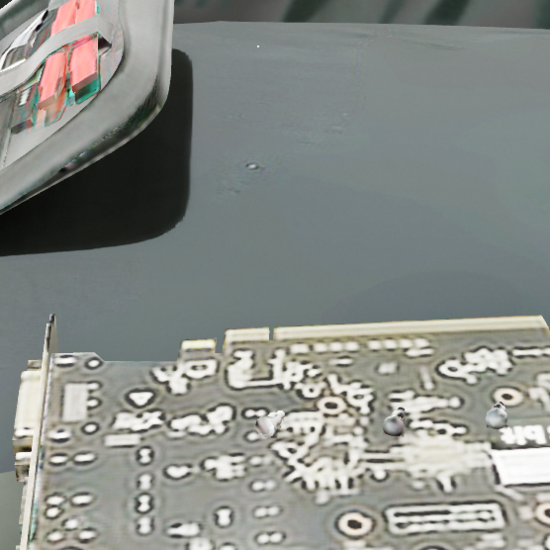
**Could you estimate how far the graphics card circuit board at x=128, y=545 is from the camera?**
31.3 cm

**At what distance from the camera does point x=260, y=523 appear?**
31.8 cm

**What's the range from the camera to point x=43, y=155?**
47.1 cm

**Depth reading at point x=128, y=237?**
50.1 cm

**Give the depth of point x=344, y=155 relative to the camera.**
55.0 cm

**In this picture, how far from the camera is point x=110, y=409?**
35.5 cm

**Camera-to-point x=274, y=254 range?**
48.9 cm

